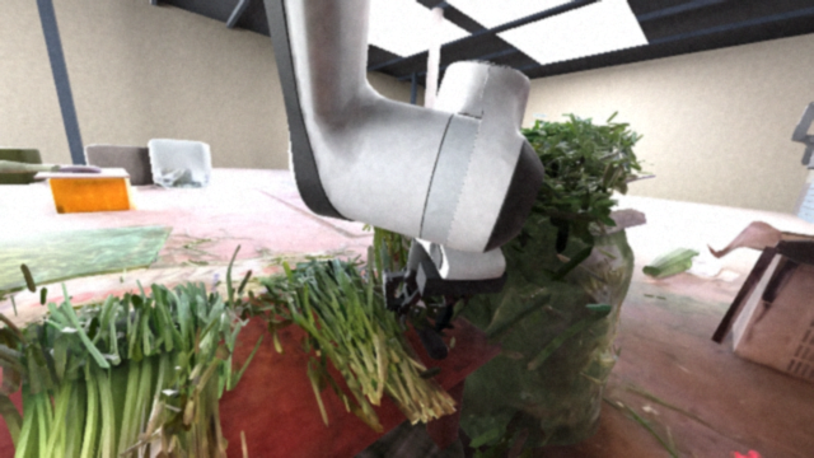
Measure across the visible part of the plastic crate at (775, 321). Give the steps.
Actual size ≈ 41.5 cm
Edge pixels: (760, 221), (760, 362)
Apparent size = 362 − 221 = 141 px
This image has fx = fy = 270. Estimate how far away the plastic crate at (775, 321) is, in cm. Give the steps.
Distance from the camera = focal length × actual size ÷ apparent size = 270 × 41.5 ÷ 141 = 79.5 cm
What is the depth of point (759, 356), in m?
0.81
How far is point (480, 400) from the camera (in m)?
0.57
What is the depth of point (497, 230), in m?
0.17
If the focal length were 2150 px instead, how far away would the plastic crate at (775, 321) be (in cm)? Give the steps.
Distance from the camera = focal length × actual size ÷ apparent size = 2150 × 41.5 ÷ 141 = 632.8 cm
